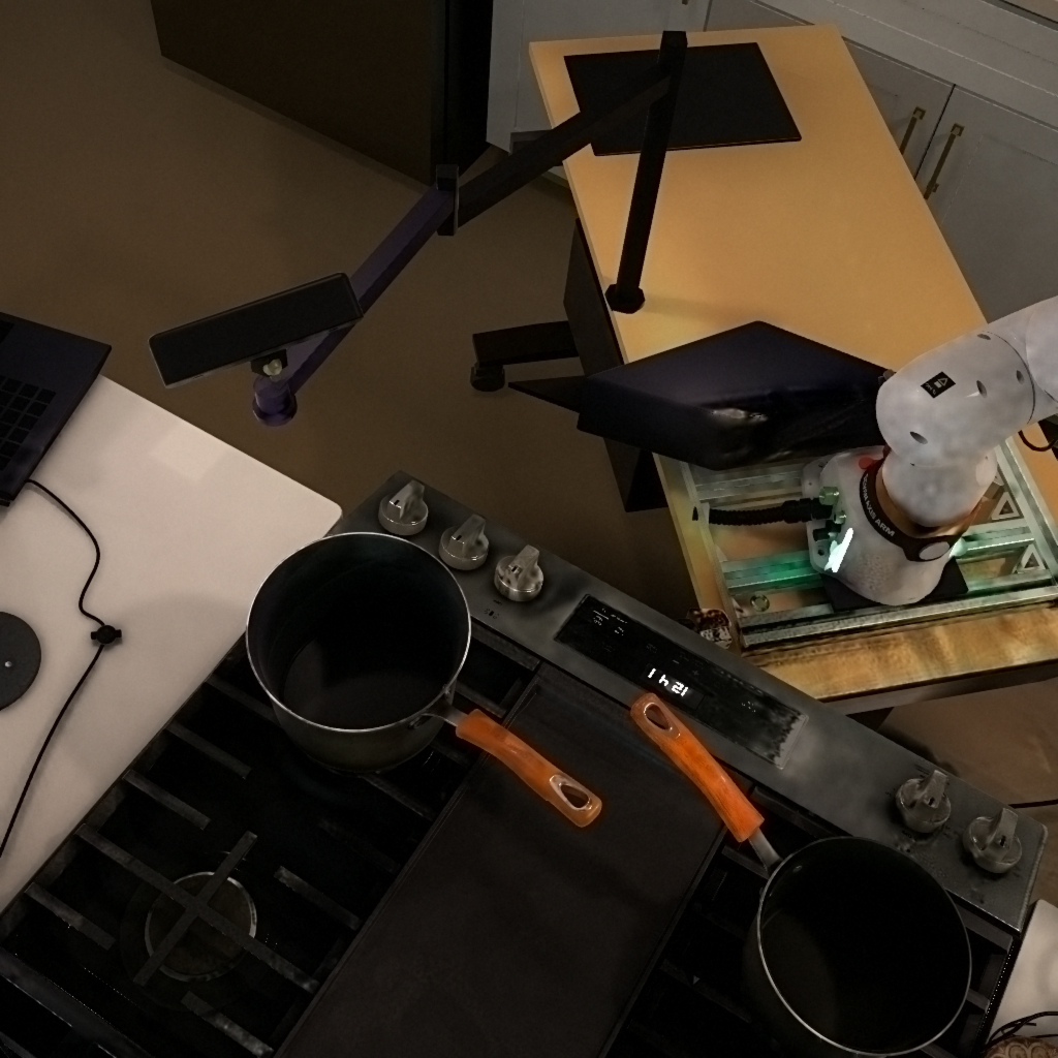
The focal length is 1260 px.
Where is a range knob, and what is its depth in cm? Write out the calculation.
Position in the image: (916, 804)
Opposite edges: (892, 803), (948, 799)
Apparent size = sqrt((948 - 892)**2 + (803 - 799)**2) = 56 px
Physical size ~ 5.2 cm
Distance from the camera = focal length * physical size / apparent size = 1260 * 5.2 / 56 = 117.0 cm
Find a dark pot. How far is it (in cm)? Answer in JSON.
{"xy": [866, 916], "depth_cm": 110.4}
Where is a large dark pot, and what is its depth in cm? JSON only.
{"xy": [365, 607], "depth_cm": 121.6}
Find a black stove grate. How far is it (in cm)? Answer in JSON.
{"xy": [89, 826], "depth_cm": 111.4}
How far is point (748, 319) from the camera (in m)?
1.779
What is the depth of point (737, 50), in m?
2.090
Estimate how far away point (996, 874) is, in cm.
116.7
